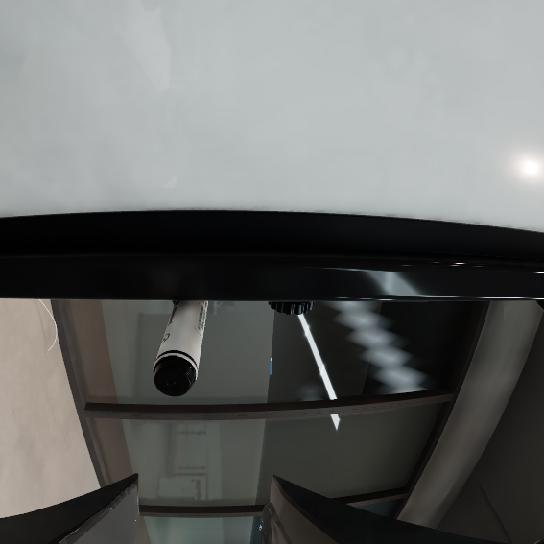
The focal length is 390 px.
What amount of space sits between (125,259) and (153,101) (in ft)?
0.224

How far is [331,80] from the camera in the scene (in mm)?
153

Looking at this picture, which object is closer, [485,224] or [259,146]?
[259,146]

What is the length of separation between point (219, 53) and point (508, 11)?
15.5 cm

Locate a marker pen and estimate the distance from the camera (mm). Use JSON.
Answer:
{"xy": [171, 369], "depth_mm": 122}

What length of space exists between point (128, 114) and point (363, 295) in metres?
0.129

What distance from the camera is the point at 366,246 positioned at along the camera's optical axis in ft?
0.588

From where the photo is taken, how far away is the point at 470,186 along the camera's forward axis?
0.179 metres

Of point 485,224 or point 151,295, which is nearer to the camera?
point 151,295

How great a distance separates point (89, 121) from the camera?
0.145m

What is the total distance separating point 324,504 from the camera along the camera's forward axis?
0.071 meters

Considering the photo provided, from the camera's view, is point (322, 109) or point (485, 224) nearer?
point (322, 109)

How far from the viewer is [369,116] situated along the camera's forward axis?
161 millimetres

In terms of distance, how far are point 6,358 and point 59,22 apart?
5.190ft

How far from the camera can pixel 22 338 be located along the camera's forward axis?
1.445 m

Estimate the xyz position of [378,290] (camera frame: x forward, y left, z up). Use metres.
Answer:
(0.173, -0.049, -0.008)

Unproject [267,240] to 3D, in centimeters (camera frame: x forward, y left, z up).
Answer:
(17.2, 0.2, 1.4)

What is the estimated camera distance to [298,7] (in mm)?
140
